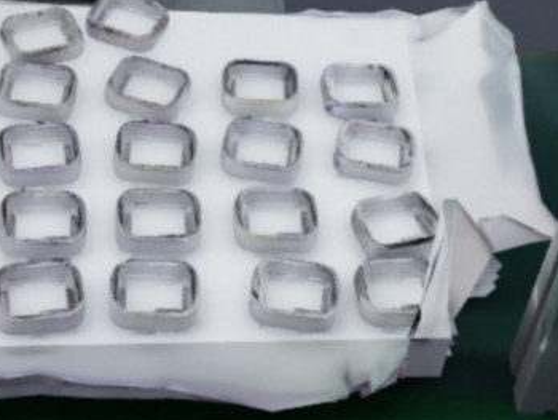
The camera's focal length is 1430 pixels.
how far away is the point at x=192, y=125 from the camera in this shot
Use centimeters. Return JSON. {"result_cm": 89.4}
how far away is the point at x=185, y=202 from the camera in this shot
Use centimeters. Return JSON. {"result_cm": 83.9}
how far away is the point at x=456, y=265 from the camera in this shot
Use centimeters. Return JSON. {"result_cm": 77.9}
